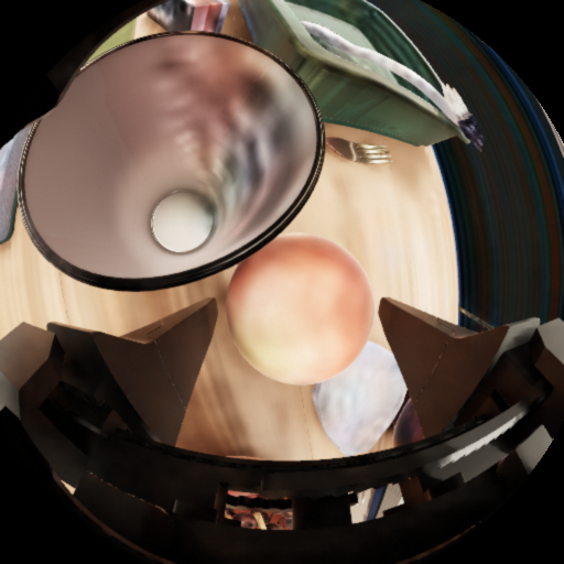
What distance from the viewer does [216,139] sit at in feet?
0.253

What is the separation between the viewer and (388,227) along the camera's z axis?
0.626ft

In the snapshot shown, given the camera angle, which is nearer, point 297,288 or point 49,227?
point 49,227

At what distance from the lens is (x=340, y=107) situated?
0.132 meters

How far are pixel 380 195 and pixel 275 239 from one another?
15.2 cm

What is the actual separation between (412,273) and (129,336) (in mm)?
246

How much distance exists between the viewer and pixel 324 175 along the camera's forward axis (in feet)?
0.531

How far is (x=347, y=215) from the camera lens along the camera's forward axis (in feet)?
0.560

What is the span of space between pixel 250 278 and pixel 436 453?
0.081 meters

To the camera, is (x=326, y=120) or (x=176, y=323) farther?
(x=326, y=120)

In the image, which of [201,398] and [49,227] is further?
[201,398]

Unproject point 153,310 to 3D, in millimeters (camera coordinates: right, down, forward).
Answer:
(-80, 17, 118)

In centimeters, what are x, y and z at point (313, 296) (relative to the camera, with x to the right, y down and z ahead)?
(1.1, 0.5, 7.6)

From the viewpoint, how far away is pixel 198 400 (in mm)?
128

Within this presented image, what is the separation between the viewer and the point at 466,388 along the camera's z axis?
0.147ft

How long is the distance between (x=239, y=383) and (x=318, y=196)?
0.500 feet

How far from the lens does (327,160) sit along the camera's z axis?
16.3 cm

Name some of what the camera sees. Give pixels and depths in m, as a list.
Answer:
- dark cup [121, 151]: 0.058 m
- white brush [451, 107]: 0.107 m
- metal fork [355, 155]: 0.171 m
